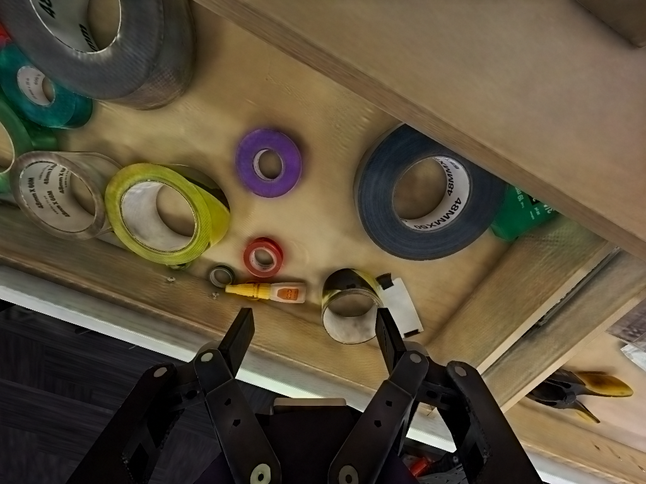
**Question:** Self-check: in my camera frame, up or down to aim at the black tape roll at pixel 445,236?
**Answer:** up

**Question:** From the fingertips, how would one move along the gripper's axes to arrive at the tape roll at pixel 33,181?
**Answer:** left: 31 centimetres, up: 8 centimetres and forward: 11 centimetres

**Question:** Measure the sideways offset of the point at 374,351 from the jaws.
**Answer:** right: 9 centimetres

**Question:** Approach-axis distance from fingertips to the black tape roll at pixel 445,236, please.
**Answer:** 9 centimetres

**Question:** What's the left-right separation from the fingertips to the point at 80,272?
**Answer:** left: 27 centimetres

